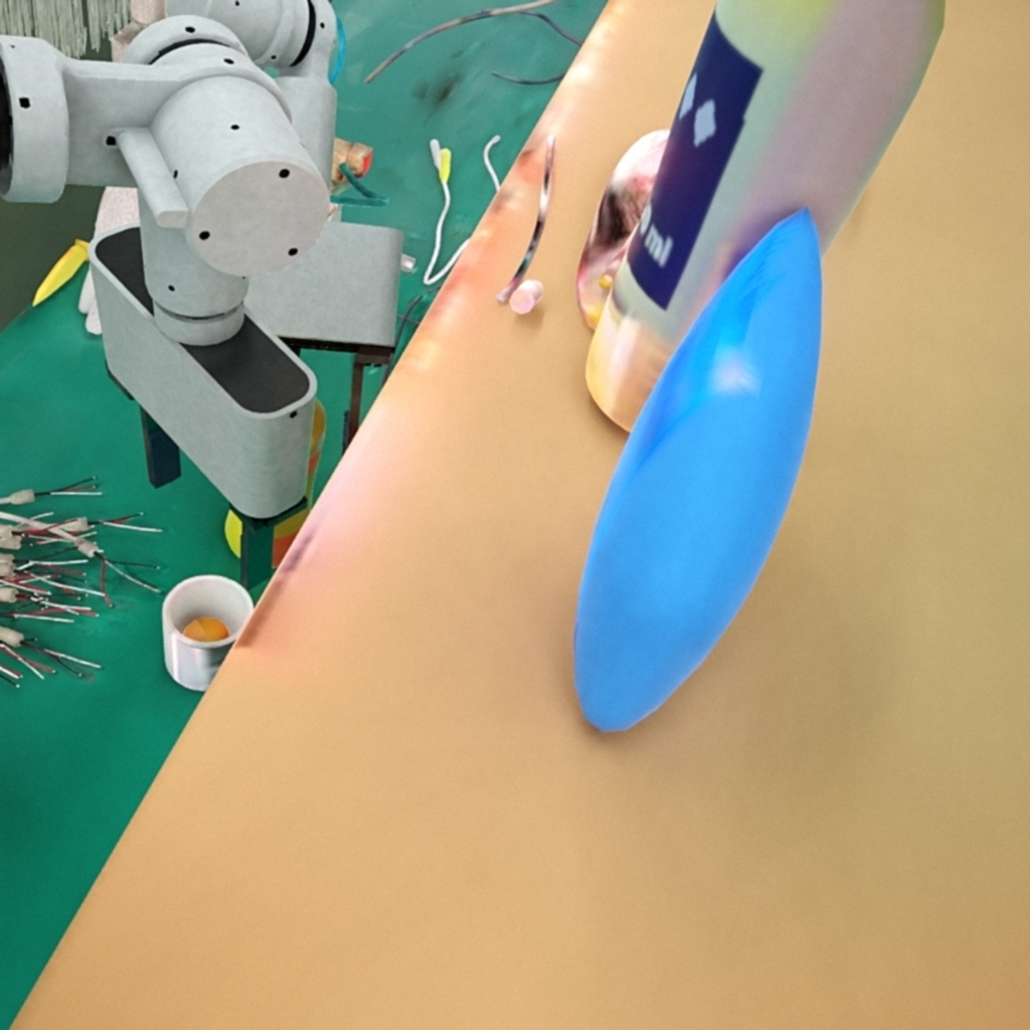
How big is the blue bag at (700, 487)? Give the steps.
Physical size: about 17.4 cm
Opposite edges: (605, 731), (809, 212)
Apparent size = sqrt((809 - 605)^2 + (731 - 212)^2) = 558 px
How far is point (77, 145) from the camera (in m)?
0.442
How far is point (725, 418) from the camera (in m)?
0.302
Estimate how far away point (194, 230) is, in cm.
43.4
